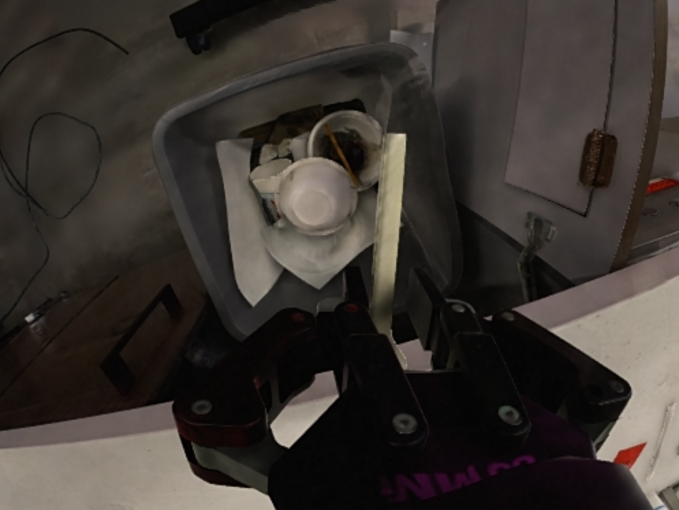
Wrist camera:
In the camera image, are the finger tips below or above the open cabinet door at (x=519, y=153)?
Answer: below
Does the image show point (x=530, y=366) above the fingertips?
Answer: no
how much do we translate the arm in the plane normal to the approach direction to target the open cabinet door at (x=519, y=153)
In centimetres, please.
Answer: right 21.5 and up 5.2
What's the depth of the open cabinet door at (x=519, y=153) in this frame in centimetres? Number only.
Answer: 37.6
